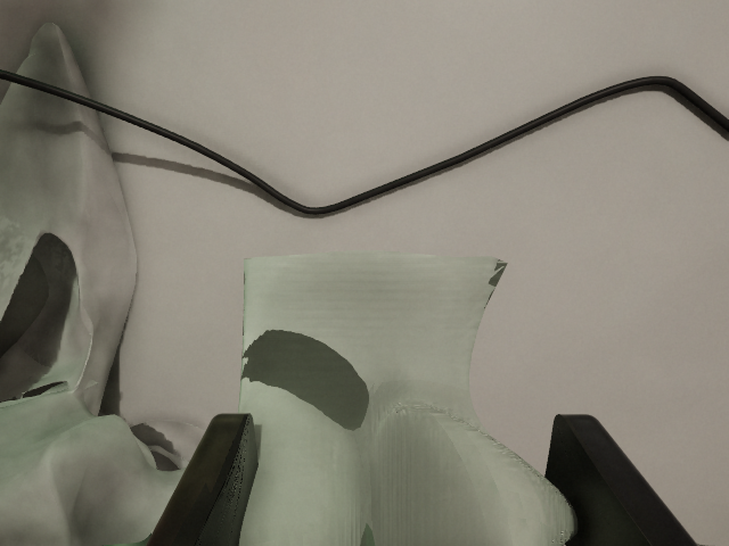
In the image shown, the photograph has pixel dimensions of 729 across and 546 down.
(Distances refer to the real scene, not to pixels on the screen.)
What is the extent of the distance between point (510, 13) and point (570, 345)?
0.539 ft

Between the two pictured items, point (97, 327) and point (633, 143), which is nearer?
point (633, 143)

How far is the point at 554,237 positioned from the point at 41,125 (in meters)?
0.252

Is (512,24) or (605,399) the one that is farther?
(605,399)

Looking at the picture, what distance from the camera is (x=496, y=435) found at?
0.261 m

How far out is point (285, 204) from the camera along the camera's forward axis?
0.737 feet

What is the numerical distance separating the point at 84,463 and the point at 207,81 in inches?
6.84

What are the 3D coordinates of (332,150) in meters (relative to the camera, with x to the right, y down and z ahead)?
(-0.016, -0.060, 0.220)

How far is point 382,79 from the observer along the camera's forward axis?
20.8 centimetres

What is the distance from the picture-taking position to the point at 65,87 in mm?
208

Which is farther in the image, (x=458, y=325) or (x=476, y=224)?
(x=476, y=224)

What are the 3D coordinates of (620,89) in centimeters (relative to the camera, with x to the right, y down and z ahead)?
(11.1, -8.0, 19.5)

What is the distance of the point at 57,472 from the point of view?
15.7 cm

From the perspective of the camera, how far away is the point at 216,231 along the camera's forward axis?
0.240 m

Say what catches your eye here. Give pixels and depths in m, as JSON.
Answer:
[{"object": "black keyboard cable", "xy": [68, 96], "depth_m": 0.191}]

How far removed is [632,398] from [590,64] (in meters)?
0.174

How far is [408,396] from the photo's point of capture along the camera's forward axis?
0.107 metres

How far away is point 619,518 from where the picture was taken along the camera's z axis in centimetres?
6.4
